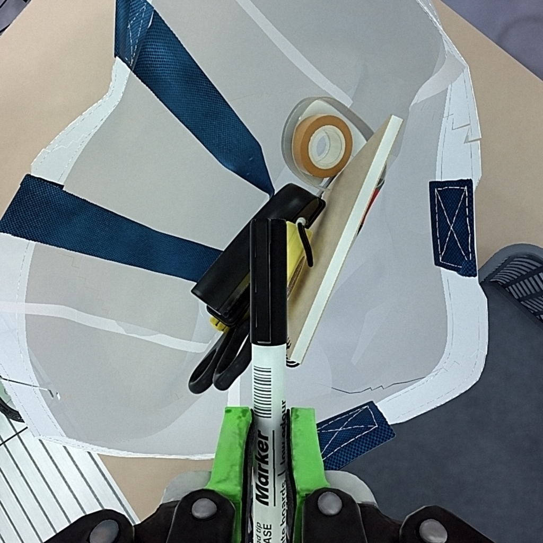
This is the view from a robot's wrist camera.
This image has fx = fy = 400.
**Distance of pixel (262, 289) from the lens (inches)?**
4.5 inches

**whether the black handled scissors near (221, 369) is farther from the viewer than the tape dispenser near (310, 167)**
No

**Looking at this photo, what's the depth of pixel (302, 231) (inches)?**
10.0 inches

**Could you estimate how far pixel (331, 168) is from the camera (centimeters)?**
32.7 centimeters

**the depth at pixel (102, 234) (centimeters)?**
26.1 centimeters

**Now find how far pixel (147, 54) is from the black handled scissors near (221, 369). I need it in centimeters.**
20.0 centimeters

